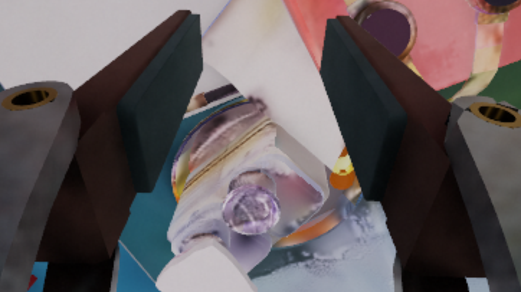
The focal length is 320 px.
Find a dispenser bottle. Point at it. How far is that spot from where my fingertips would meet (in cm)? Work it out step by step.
Where the fingertips would meet: pixel (262, 42), depth ≈ 10.6 cm
Dispenser bottle: pixel (232, 193), depth ≈ 19.7 cm
Forward = object depth − fingertip depth = 19.7 − 10.6 = 9.1 cm
Right of the fingertips ≈ -1.7 cm
Down from the fingertips ≈ 7.5 cm
Total distance = √(forward² + right² + down²) = √(9.1² + (-1.7)² + 7.5²) = 11.9 cm
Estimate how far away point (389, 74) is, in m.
0.062
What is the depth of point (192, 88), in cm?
9.3
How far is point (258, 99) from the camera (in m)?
0.252
